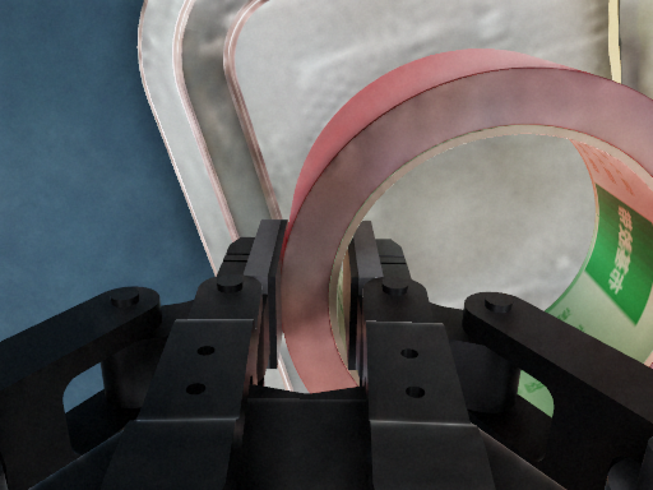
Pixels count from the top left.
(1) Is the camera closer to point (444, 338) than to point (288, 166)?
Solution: yep
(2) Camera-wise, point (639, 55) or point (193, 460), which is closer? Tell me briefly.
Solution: Looks like point (193, 460).
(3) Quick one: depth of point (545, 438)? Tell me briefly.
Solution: About 107 mm from the camera.
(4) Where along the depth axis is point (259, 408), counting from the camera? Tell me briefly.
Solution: Close to 84 mm.
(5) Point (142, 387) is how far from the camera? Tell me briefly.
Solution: Around 111 mm.
